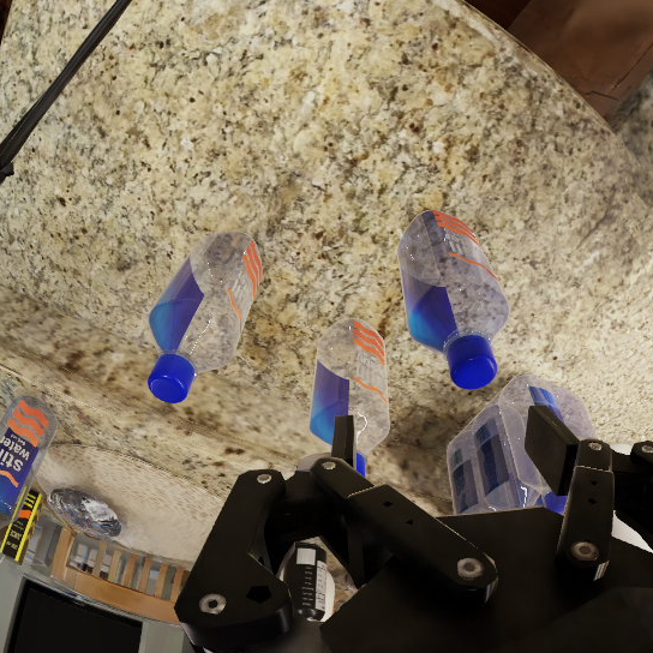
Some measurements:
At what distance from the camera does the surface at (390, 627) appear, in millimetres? 58 mm.
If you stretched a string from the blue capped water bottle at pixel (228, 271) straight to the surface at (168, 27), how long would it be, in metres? 0.221 m.
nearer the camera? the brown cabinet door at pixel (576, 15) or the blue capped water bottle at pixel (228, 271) The blue capped water bottle.
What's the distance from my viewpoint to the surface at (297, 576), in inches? 19.5 in.
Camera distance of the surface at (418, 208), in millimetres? 347 mm.
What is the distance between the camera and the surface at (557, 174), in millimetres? 307 mm.
